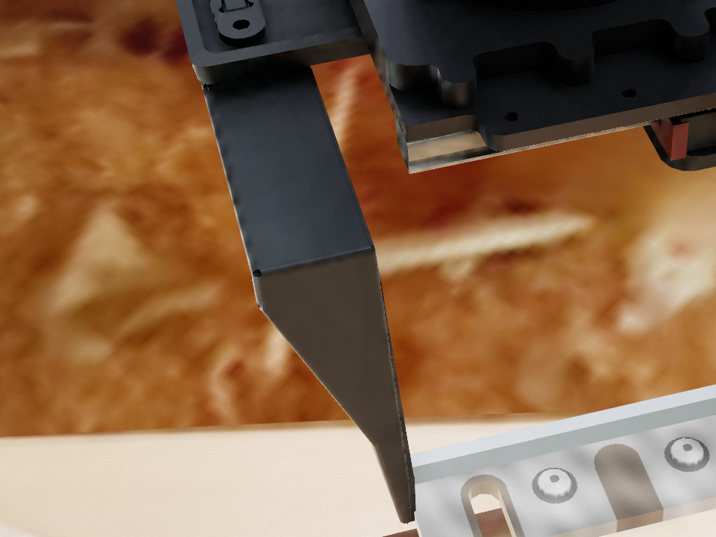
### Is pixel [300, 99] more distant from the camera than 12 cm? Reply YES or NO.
YES.

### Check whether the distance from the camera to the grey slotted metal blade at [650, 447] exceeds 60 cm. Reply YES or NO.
NO.

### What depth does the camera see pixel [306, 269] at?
26.4 cm.

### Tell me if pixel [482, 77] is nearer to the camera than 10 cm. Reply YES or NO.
NO.

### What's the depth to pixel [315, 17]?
30.7 cm.

